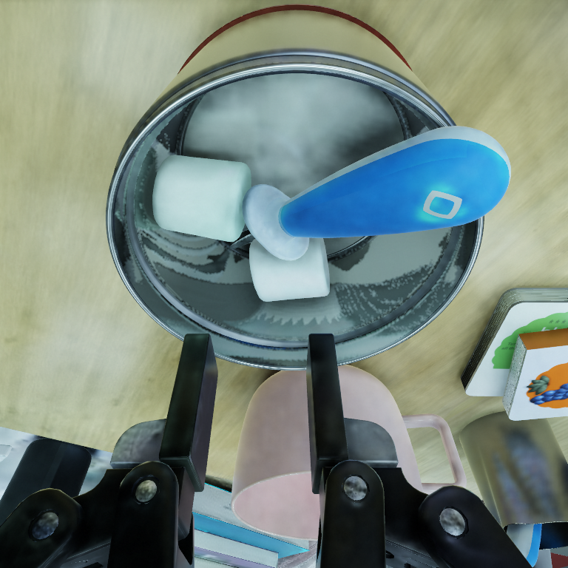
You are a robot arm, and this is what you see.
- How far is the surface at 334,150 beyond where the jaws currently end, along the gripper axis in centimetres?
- Around 8.0 centimetres forward.
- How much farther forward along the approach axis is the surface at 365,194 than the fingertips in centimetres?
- 1.4 centimetres in the pointing direction.
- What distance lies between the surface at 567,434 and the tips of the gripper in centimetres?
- The gap is 38.0 centimetres.
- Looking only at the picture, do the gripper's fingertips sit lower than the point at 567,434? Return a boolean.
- False.
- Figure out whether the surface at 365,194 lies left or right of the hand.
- Right, that's it.
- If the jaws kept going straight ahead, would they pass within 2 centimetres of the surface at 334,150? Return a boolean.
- False
